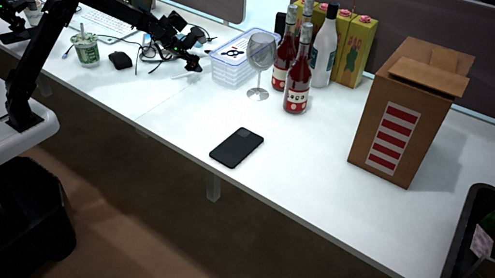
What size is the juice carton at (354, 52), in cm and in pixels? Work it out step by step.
Actual size ≈ 25.4 cm
Endpoints: (345, 86), (366, 15)
Size in the image = √((366 − 345)² + (86 − 15)²) = 74 px
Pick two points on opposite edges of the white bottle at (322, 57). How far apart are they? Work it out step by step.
Actual size ≈ 30.0 cm
Endpoints: (315, 88), (335, 1)
Size in the image = √((335 − 315)² + (88 − 1)²) = 89 px
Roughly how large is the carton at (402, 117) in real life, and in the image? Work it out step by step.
Actual size ≈ 36.8 cm
Endpoints: (375, 175), (437, 45)
Size in the image = √((437 − 375)² + (175 − 45)²) = 144 px
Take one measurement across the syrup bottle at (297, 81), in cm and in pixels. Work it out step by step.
Actual size ≈ 29.4 cm
Endpoints: (293, 114), (306, 22)
Size in the image = √((306 − 293)² + (114 − 22)²) = 93 px
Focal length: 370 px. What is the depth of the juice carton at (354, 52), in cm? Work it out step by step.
Depth = focal length × actual size / size in the image = 370 × 25.4 / 74 = 127.0 cm
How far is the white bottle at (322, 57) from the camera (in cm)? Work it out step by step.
Depth = focal length × actual size / size in the image = 370 × 30.0 / 89 = 124.7 cm
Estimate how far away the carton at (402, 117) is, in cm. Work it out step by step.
Depth = focal length × actual size / size in the image = 370 × 36.8 / 144 = 94.6 cm
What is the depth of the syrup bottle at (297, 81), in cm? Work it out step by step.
Depth = focal length × actual size / size in the image = 370 × 29.4 / 93 = 117.0 cm
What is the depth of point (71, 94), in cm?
245.3
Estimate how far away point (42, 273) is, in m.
1.524
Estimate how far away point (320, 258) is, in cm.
164.1
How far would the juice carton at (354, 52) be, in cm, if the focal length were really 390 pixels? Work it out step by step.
Depth = focal length × actual size / size in the image = 390 × 25.4 / 74 = 133.9 cm
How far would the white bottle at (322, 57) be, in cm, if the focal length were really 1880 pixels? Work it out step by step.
Depth = focal length × actual size / size in the image = 1880 × 30.0 / 89 = 633.7 cm
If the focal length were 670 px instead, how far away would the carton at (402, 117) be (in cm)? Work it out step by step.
Depth = focal length × actual size / size in the image = 670 × 36.8 / 144 = 171.2 cm
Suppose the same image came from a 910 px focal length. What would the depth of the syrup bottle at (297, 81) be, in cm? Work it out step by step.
Depth = focal length × actual size / size in the image = 910 × 29.4 / 93 = 287.7 cm
